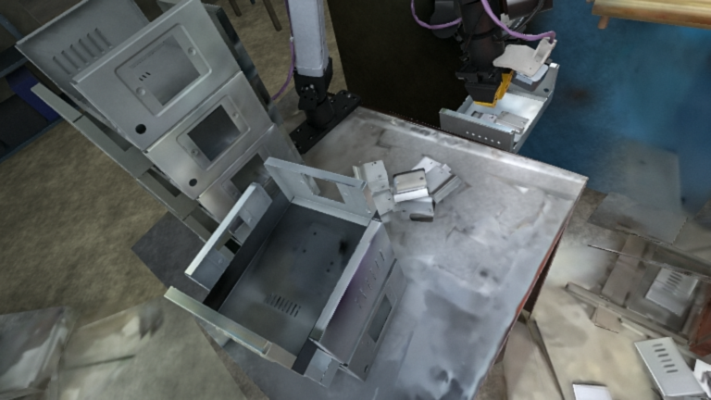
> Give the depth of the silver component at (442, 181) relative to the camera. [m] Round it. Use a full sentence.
Judging by eye, the silver component at (442, 181) is 0.66 m from the camera.
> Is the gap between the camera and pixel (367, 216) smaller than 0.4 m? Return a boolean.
False
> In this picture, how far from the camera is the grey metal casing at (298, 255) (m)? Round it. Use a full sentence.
Looking through the camera, the grey metal casing at (298, 255) is about 0.50 m away.
